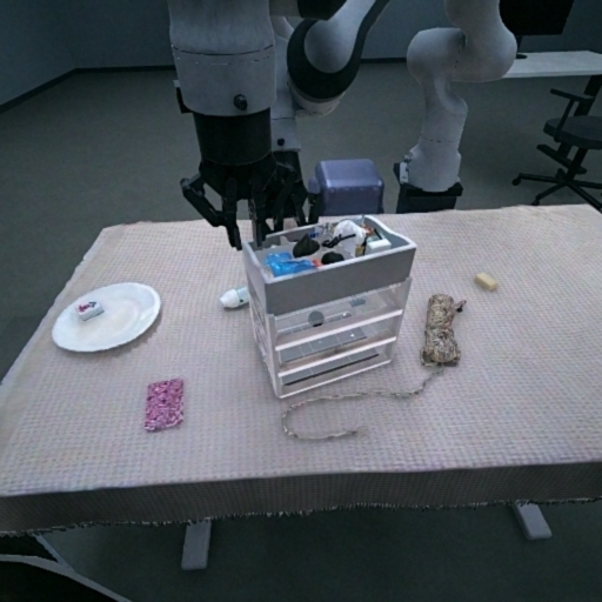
In camera coordinates, the spot at pixel x=516, y=443 has a depth of 525 mm.
Between the spot at pixel x=292, y=212 and the white bottle at x=235, y=296, the one lying at greater depth is the white bottle at x=235, y=296.
The 3D distance between the white drawer cabinet at x=340, y=289 and the white bottle at x=235, y=296 comes to 308 mm.
The direct distance between the white plate at x=133, y=320 and the pink patterned rectangle at x=158, y=401 works out to 213 mm.
Along the camera's viewing axis, the pink patterned rectangle at x=158, y=401 is 581 mm out.
The estimated depth of the white drawer cabinet at x=340, y=289 from the camera is 477 mm.
